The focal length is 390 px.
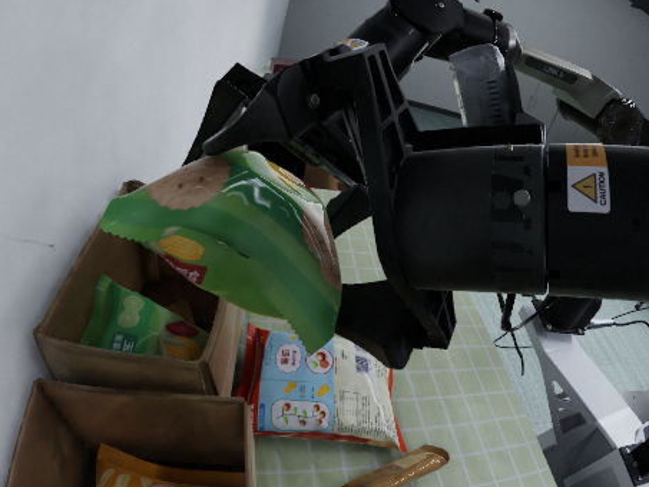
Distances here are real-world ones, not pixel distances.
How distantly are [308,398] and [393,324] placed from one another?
27.4 cm

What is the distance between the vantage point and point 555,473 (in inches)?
24.17

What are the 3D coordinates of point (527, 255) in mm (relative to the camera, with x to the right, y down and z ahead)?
(63, 2, 111)

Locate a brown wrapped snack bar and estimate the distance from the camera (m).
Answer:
(381,477), 0.372 m

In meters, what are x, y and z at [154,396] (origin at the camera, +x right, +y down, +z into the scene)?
(-0.149, 0.122, 0.295)

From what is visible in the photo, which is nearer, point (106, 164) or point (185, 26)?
point (106, 164)

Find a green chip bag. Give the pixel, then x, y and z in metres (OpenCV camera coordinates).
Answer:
[221,212], at (-0.046, -0.014, 0.171)

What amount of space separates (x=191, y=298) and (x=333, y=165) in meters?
0.39

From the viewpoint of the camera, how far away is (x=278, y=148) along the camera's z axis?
51.81 inches

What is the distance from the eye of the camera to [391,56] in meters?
0.27

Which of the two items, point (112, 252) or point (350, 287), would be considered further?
point (112, 252)

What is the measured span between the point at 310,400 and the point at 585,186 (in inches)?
15.24

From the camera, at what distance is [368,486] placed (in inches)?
14.12

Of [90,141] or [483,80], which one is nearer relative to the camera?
[483,80]

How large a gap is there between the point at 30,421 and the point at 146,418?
11.4cm

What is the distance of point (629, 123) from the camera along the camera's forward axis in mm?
329

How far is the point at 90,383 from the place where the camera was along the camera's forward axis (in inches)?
12.13

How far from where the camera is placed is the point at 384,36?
0.27 meters

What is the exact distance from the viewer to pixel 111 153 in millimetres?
460
